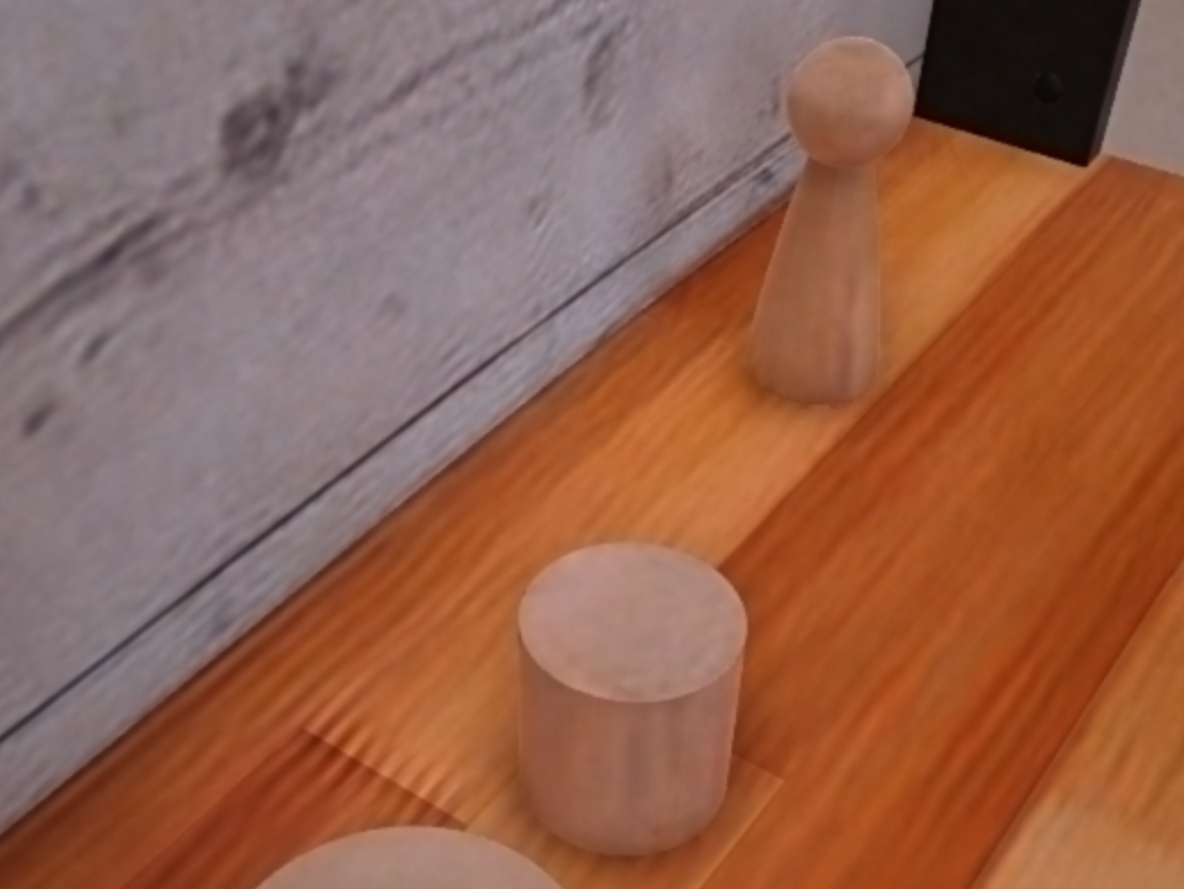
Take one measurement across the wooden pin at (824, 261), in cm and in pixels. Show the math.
Actual size: about 6.2 cm
Edges: (806, 402), (855, 36)
Apparent size = sqrt((855 - 806)^2 + (402 - 36)^2) = 369 px
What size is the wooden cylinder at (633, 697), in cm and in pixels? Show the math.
Actual size: about 4.1 cm
Edges: (633, 542), (633, 854)
Apparent size = 854 - 542 = 312 px
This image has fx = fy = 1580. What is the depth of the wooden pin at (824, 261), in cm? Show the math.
Depth = focal length * actual size / apparent size = 1580 * 6.2 / 369 = 26.5 cm
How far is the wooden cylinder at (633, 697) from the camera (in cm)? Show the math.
Depth = focal length * actual size / apparent size = 1580 * 4.1 / 312 = 20.8 cm
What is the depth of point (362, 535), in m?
0.254
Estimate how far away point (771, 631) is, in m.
0.238
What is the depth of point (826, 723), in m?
0.225
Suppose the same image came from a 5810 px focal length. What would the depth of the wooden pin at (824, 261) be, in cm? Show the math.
Depth = focal length * actual size / apparent size = 5810 * 6.2 / 369 = 97.6 cm
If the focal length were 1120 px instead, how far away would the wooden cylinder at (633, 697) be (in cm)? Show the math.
Depth = focal length * actual size / apparent size = 1120 * 4.1 / 312 = 14.7 cm
